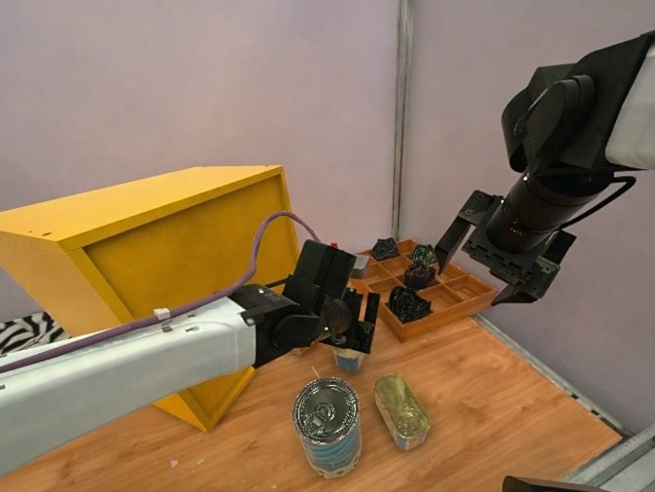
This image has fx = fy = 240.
Which is nearer to us in this shot, the gold-lidded sardine can at pixel [407, 408] or the blue soup can at pixel [336, 423]?
[A] the gold-lidded sardine can
[B] the blue soup can
B

what's the real distance the gold-lidded sardine can at pixel [407, 408] to the blue soup can at pixel [336, 423]
[A] 0.08 m
[B] 0.12 m
B

What gripper opening do I need for the gold-lidded sardine can at pixel [407, 408]?
[A] 0.01 m
[B] 0.04 m
[C] 0.06 m
[D] 0.02 m
C

